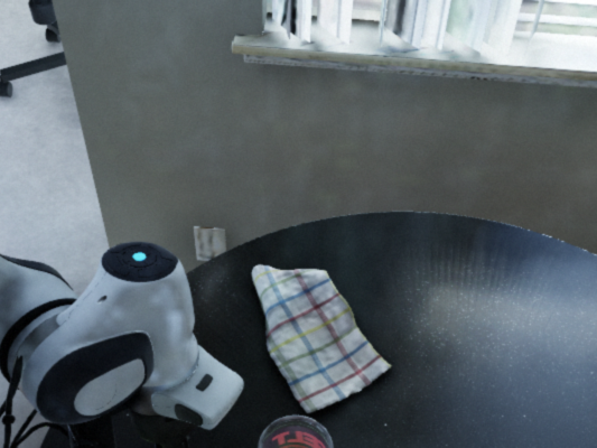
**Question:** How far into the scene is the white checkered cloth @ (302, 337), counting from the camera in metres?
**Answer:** 1.13 m

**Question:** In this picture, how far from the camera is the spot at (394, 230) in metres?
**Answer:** 1.30 m

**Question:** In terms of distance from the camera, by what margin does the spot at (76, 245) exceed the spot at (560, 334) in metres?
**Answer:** 1.10 m

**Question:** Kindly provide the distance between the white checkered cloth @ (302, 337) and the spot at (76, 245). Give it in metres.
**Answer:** 1.30 m

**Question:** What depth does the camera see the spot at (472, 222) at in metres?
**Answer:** 1.32 m

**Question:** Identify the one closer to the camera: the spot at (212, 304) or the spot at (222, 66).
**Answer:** the spot at (212, 304)

